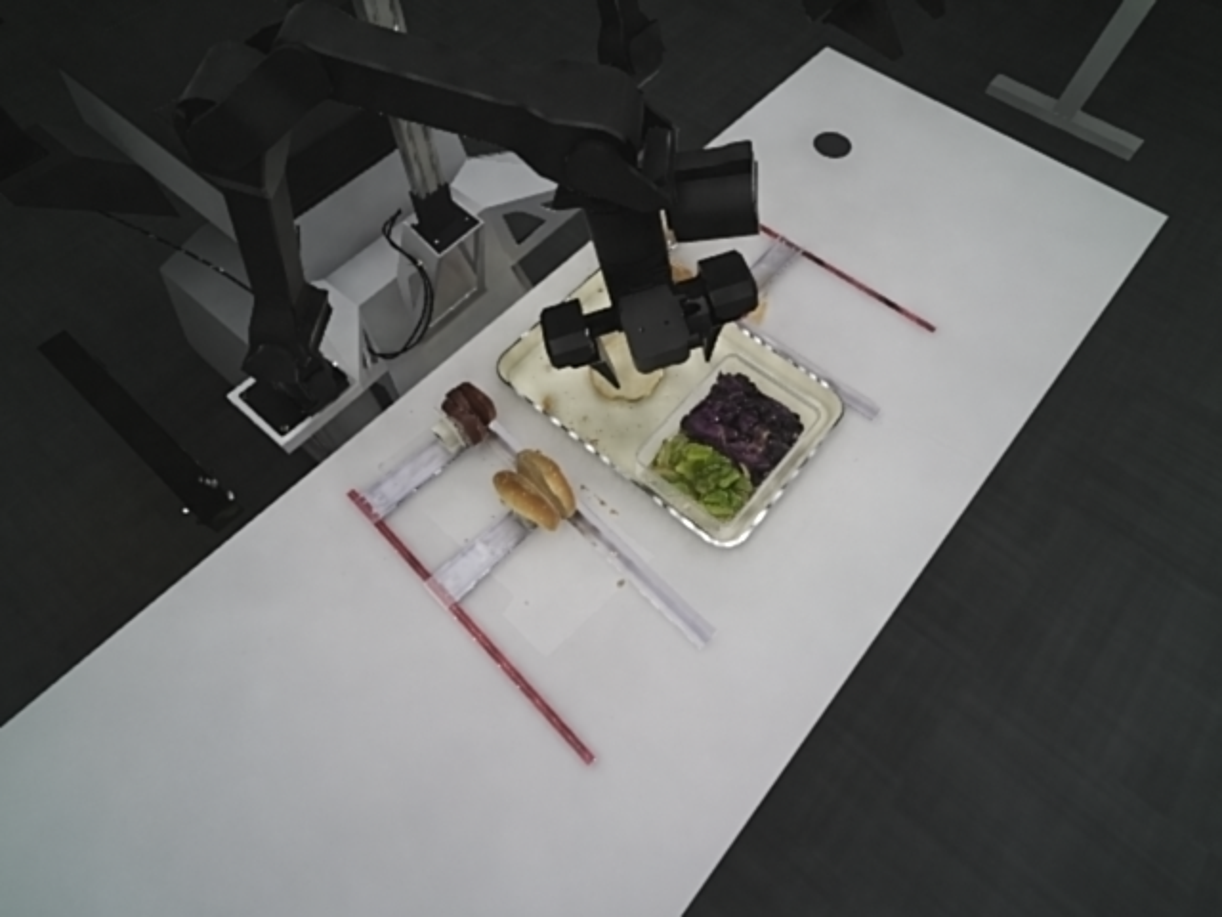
How much is the width of the clear plastic container at (808,404) in cm? Roughly is fine.
13

How long is the clear plastic container at (808,404) physically in cm? Roughly is fine.
20

Estimate the camera's range to the lettuce leaf at (709,472). (Unit: cm) Roughly is fine.
74

The clear plastic container at (808,404) is how far from the camera in cm? Roughly is fine.
77

